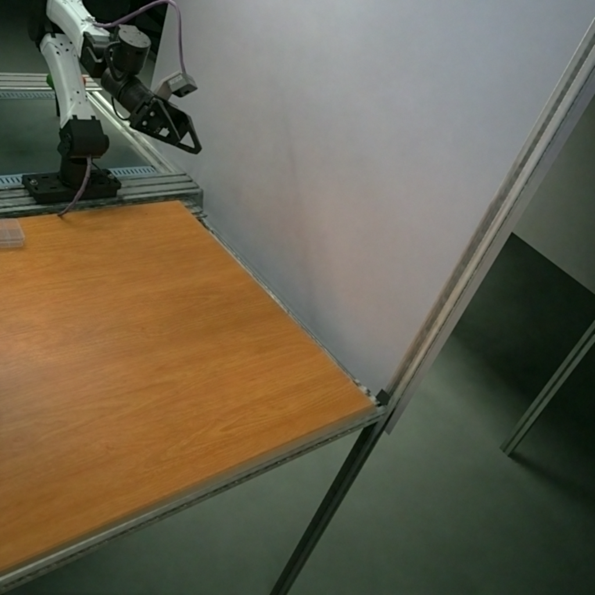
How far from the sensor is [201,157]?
5.604ft

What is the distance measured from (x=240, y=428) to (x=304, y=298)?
432 millimetres

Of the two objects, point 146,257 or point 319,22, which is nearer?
point 319,22

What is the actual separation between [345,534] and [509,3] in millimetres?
1485

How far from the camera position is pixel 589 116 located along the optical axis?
206.6 centimetres

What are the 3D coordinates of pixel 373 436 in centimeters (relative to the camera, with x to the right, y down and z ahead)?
(15.0, 27.5, 138.9)

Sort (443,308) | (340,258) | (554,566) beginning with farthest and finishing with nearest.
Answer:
(554,566)
(340,258)
(443,308)

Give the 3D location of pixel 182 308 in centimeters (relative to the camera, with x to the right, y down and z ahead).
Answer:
(-22.1, 2.1, 135.0)

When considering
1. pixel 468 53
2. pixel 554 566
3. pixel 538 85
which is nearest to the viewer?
pixel 538 85

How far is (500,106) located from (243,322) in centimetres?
61.6

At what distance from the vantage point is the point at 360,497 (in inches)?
84.15

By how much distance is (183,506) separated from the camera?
1.040 m

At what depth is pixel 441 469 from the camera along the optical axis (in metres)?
2.346

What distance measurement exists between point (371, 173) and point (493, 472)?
1.481 metres

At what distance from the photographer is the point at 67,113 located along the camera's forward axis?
141.7 centimetres

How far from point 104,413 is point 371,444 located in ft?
1.838

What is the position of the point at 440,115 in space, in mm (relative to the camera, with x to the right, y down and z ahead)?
(239, -306, 1179)

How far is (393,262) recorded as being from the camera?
4.311ft

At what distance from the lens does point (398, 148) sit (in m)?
1.256

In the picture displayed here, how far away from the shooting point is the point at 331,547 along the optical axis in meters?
1.960

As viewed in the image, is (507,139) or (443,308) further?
(443,308)

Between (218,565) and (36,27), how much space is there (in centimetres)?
133.7

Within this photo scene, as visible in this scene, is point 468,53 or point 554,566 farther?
point 554,566
